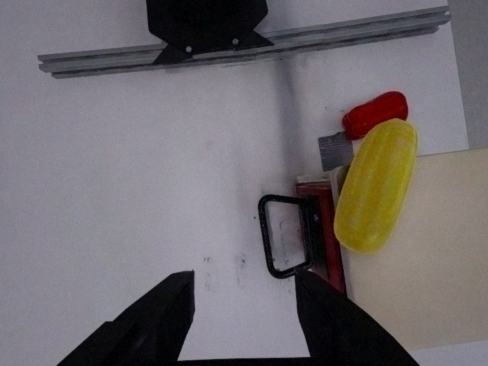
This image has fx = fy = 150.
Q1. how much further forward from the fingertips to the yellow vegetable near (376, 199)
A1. That'd be 0.2 inches.

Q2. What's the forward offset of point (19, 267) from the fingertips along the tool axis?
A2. 5.6 inches ahead.

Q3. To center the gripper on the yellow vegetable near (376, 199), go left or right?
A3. Confirmed: right.

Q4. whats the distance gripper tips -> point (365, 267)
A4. Close to 4.0 inches.

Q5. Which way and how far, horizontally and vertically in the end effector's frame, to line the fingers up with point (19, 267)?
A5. Shift 13.1 inches left and 2.5 inches down.

